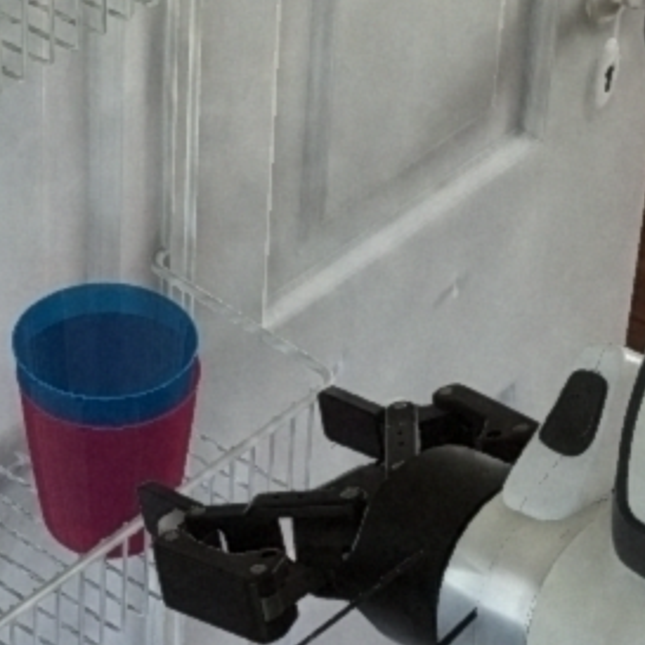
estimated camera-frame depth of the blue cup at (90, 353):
1.4 m.
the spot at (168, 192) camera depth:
1.4 m.
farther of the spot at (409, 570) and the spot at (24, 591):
The spot at (24, 591).
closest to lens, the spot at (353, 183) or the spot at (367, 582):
The spot at (367, 582).
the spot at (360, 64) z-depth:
1.5 m.
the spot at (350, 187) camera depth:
1.6 m.
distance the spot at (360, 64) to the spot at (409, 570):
0.5 m.
